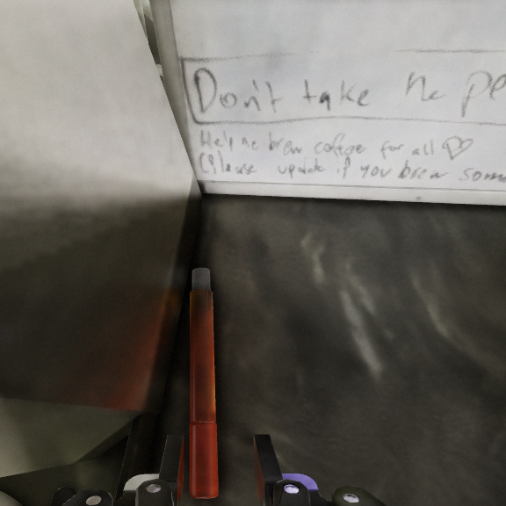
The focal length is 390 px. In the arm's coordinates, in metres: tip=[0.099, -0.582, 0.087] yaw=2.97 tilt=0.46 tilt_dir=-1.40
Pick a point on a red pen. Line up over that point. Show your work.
Red pen: at (198, 365)
Where the gripper would land: (238, 448)
Error right in the image ≈ -0.024 m
Error up in the image ≈ 0.051 m
Image right, in the arm's axes = (cos(yaw), sin(yaw)) = (cos(2.97), sin(2.97)) = (-0.985, 0.171)
Image up, in the arm's axes = (-sin(yaw), cos(yaw)) = (-0.171, -0.985)
Move = error right × image right + error up × image up = -0.024 × (-0.985, 0.171) + 0.051 × (-0.171, -0.985) = (0.015, -0.054) m
Goal = tip + move = (0.099, -0.582) + (0.015, -0.054) = (0.114, -0.636) m
Length of the move = √(0.015² + (-0.054)²) = 0.056 m
Lined up to begin with (within 0.02 m)? 0.056 ≥ 0.02, so no
